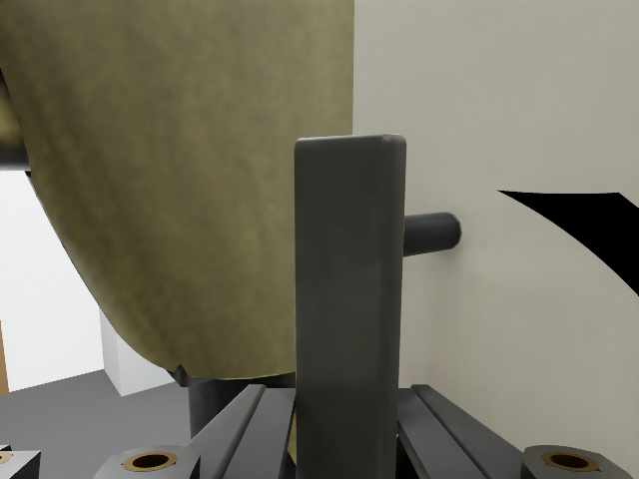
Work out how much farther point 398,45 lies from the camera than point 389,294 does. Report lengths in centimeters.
Depth difference is 3.6 cm.
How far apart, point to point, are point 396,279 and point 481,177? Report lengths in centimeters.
Estimated: 3.6 cm.
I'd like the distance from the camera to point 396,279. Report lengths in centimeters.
Close to 8.3 cm.
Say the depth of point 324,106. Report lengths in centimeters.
The camera is 17.8 cm from point 324,106.
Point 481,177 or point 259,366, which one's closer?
Pretty sure it's point 481,177.
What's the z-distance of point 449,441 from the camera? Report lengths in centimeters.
It's about 7.7 cm away.
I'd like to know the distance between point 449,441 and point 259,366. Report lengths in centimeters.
The distance is about 12.2 cm.
